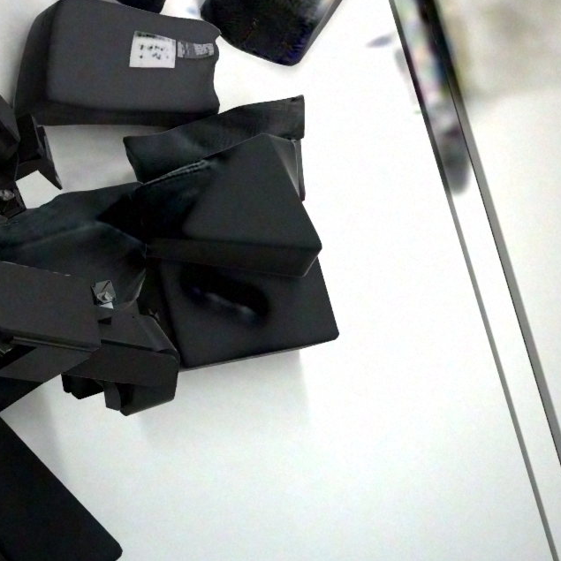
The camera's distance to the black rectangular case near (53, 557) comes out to 1.9 m.
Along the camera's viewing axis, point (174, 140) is 2.0 m out.
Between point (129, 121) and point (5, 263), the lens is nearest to point (5, 263).
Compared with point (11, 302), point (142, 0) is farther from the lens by 0.6 m.
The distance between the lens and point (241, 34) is 2.2 m.
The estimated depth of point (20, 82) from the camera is 2.0 m.
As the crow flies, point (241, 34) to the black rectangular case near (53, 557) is 0.8 m.
